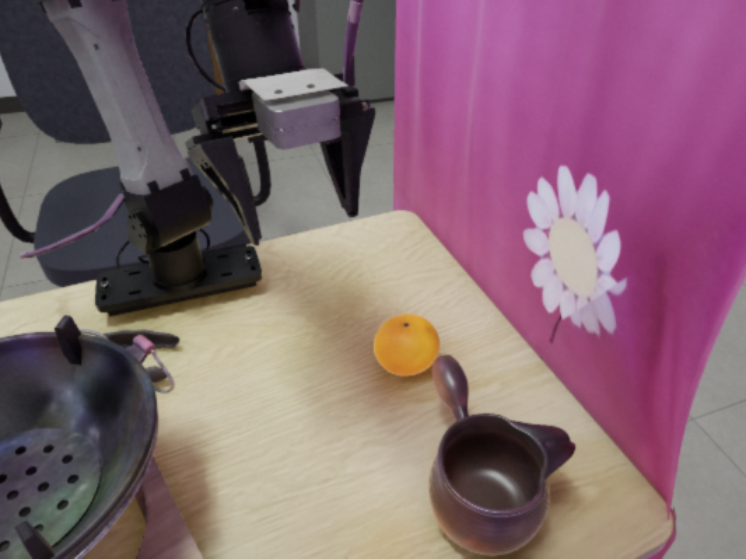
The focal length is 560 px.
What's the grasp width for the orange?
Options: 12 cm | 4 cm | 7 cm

7 cm

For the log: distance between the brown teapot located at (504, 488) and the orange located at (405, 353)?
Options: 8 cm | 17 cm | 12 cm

17 cm

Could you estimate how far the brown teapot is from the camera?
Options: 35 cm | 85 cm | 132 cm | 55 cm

55 cm

